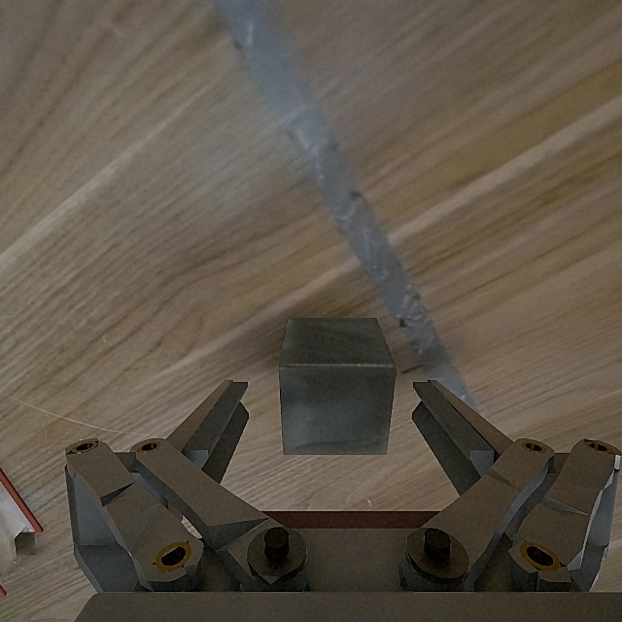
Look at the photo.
Does a 1 inch opening suffice to grasp the small grey block across its width?
no
Estimate depth: the small grey block. Use inches.
around 6.3 inches
